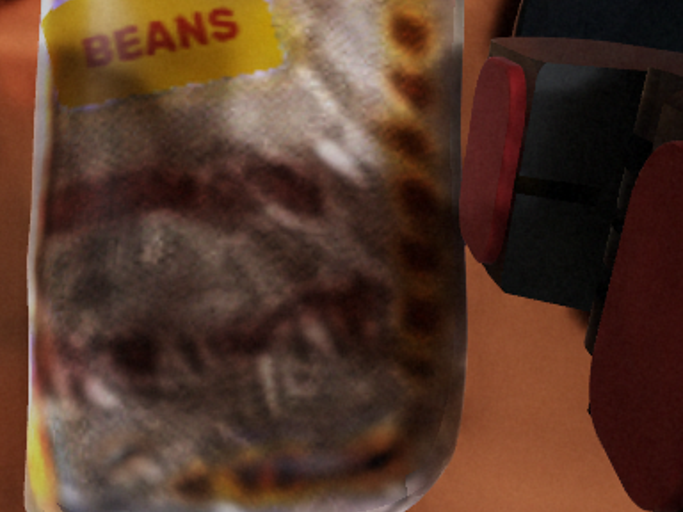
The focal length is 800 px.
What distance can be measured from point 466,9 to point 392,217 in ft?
0.48

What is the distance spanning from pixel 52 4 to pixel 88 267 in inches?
2.73

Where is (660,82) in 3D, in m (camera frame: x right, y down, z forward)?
(0.040, -0.022, 0.111)

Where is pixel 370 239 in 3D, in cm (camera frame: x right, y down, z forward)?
(0.6, -0.3, 17.3)

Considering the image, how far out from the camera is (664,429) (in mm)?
78

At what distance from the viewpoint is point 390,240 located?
174mm

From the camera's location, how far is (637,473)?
0.271 feet

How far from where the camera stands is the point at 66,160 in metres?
0.18

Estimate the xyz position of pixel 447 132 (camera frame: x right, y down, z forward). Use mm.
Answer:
(22, -27, 184)

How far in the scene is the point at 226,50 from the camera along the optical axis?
182 mm

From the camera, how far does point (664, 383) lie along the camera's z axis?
0.08 meters

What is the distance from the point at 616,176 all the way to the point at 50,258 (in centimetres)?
11.3

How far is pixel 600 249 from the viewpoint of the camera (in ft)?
0.44

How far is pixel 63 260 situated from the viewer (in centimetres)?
16.8

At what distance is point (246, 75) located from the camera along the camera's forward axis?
0.594ft

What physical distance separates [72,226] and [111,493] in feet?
0.19
